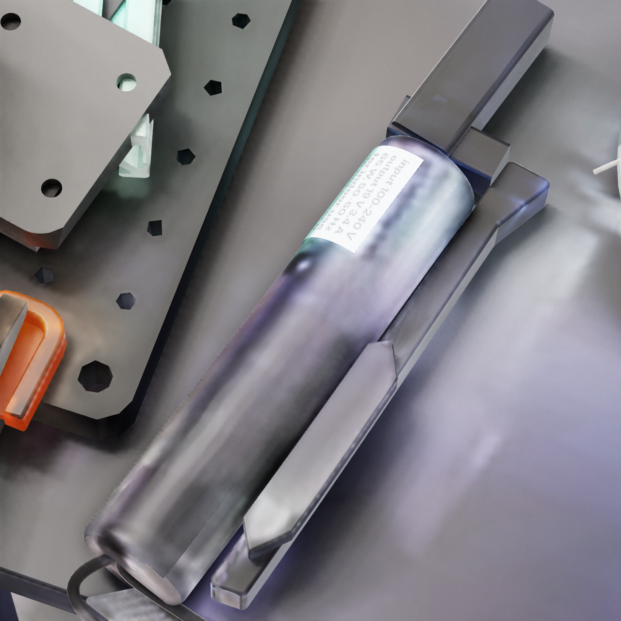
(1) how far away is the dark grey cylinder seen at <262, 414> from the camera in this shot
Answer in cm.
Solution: approximately 63.7 cm
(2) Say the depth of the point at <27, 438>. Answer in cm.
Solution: approximately 66.7 cm
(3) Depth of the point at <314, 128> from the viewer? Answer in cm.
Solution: approximately 71.4 cm
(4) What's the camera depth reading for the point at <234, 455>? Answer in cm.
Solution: approximately 63.2 cm
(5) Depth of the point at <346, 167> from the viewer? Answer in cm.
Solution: approximately 70.9 cm
